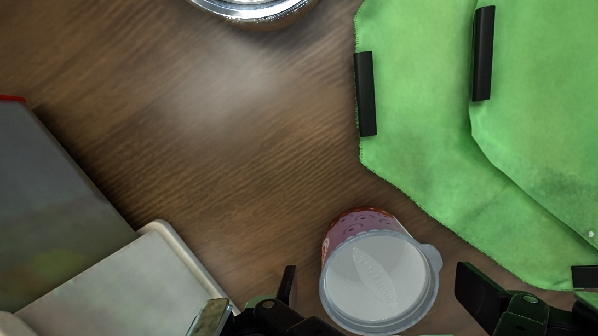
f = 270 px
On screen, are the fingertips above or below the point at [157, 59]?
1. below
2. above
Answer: 1
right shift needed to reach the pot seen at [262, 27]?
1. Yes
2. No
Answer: 2
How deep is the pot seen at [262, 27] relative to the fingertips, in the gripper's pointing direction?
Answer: 11 millimetres
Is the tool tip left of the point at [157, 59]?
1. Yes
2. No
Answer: 2
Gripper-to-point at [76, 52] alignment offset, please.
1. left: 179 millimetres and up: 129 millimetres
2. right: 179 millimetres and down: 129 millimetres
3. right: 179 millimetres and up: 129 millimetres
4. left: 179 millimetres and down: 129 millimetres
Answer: 1
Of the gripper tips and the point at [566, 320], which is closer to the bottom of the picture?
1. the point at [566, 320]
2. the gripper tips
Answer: 1
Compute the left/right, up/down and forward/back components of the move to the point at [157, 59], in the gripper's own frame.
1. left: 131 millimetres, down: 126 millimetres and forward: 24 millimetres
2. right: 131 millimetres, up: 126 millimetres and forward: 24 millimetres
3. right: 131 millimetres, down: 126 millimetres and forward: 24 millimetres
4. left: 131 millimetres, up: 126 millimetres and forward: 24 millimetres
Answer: 4
